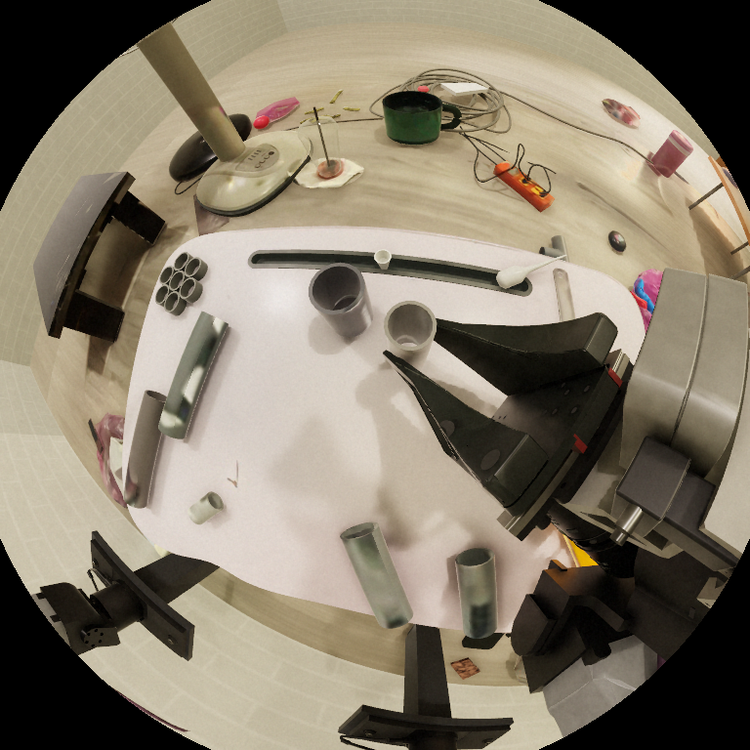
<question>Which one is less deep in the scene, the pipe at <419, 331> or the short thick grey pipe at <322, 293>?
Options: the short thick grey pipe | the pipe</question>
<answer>the pipe</answer>
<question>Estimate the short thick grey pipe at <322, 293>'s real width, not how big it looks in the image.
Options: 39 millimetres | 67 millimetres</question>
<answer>39 millimetres</answer>
